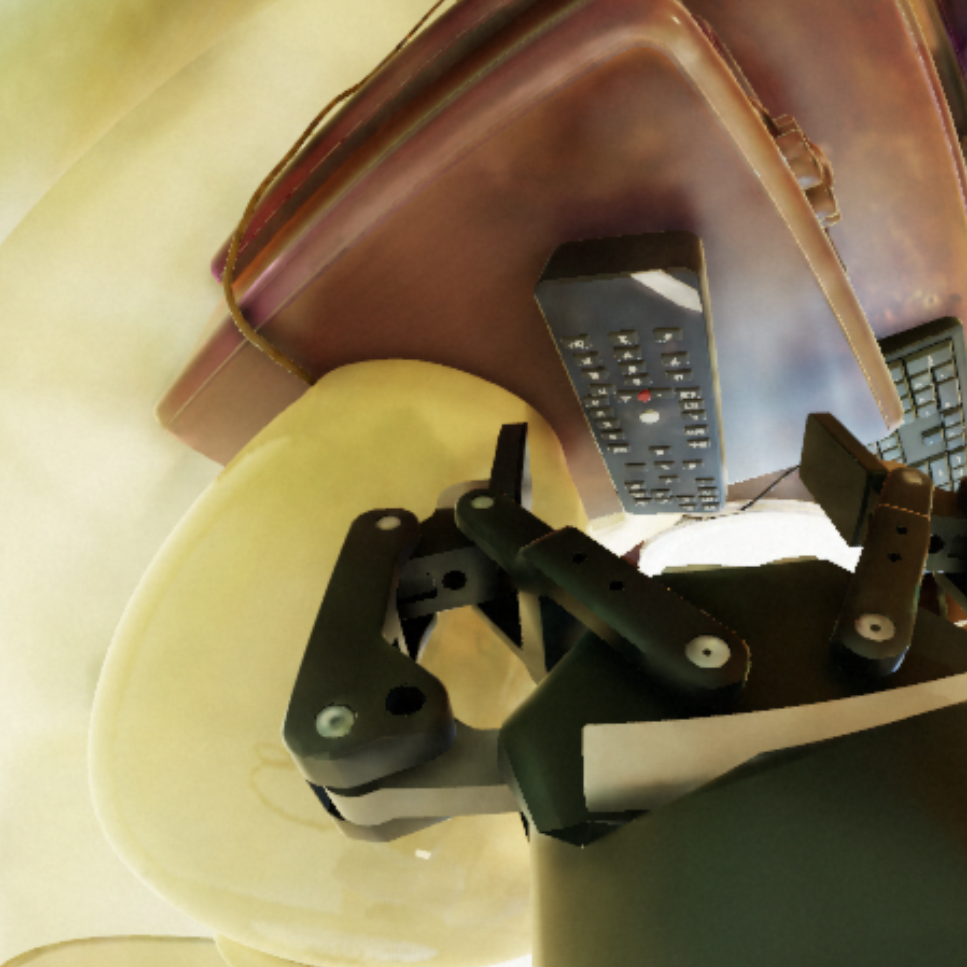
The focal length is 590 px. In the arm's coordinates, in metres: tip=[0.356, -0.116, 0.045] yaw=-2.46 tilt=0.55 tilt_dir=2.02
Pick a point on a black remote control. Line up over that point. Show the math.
Black remote control: pixel (612, 289)
Where the gripper would land: (663, 340)
Error right in the image: about -0.018 m
Error up in the image: about 0.021 m
Image right, in the arm's axes = (cos(yaw), sin(yaw)) = (cos(-2.46), sin(-2.46)) = (-0.777, -0.630)
Image up, in the arm's axes = (-sin(yaw), cos(yaw)) = (0.630, -0.777)
Move = error right * image right + error up * image up = -0.018 * (-0.777, -0.630) + 0.021 * (0.630, -0.777) = (0.027, -0.005) m
New position = tip + move = (0.356, -0.116) + (0.027, -0.005) = (0.383, -0.121) m
Length of the move = sqrt(0.027^2 + (-0.005)^2) = 0.027 m
Lined up already (within 0.02 m)? 0.027 >= 0.02, so no
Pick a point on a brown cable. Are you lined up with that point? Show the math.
Brown cable: pixel (265, 347)
Where the gripper would land: (663, 340)
Error right in the image: about -0.169 m
Error up in the image: about -0.033 m
Image right, in the arm's axes = (cos(yaw), sin(yaw)) = (cos(-2.46), sin(-2.46)) = (-0.777, -0.630)
Image up, in the arm's axes = (-sin(yaw), cos(yaw)) = (0.630, -0.777)
Move = error right * image right + error up * image up = -0.169 * (-0.777, -0.630) + (-0.033) * (0.630, -0.777) = (0.111, 0.132) m
New position = tip + move = (0.356, -0.116) + (0.111, 0.132) = (0.467, 0.016) m
Length of the move = sqrt(0.111^2 + 0.132^2) = 0.172 m
Lined up (within 0.02 m)? 0.172 >= 0.02, so no
